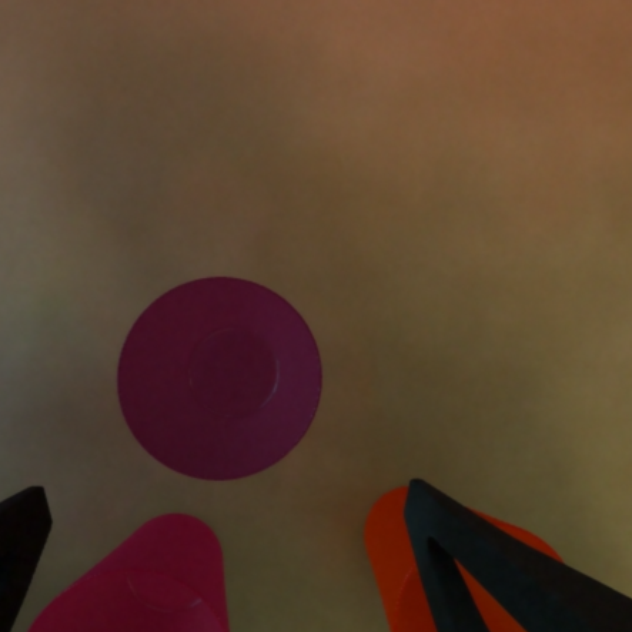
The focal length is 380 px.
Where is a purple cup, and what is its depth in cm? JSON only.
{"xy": [231, 378], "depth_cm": 22.7}
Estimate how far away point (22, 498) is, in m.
0.090
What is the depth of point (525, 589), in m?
0.063
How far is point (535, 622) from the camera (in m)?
0.061
